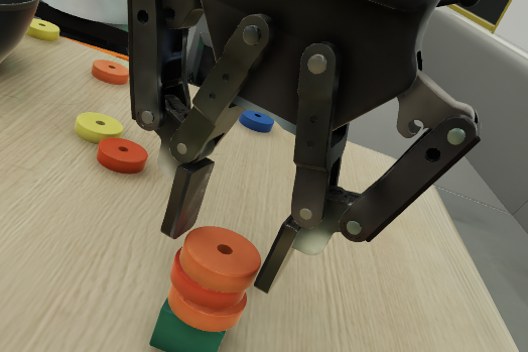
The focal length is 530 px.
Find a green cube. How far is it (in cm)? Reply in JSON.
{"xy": [178, 332], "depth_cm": 24.6}
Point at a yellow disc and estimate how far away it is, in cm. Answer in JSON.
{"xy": [88, 125], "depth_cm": 40.0}
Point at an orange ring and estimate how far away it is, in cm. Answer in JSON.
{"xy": [110, 73], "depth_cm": 50.7}
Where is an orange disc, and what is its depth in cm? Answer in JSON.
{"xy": [232, 266], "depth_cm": 23.0}
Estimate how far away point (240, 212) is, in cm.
39.0
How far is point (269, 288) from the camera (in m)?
0.224
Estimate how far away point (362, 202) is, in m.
0.191
